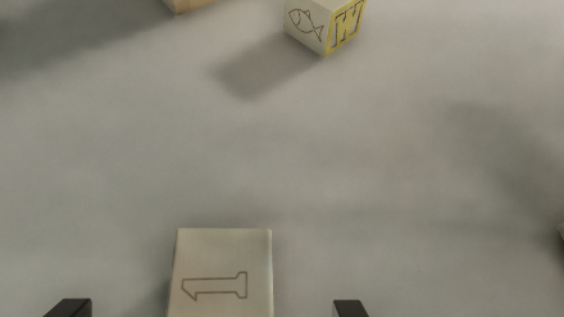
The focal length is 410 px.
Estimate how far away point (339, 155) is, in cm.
17.9
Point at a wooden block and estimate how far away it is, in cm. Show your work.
Location: (215, 302)
Endpoints: (167, 291), (272, 291)
Apparent size = 272 − 167 = 105 px
True size ≈ 3.0 cm
Depth = focal length × true size / apparent size = 410 × 3.0 / 105 = 11.7 cm
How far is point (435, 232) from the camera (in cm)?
15.8
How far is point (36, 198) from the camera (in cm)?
16.6
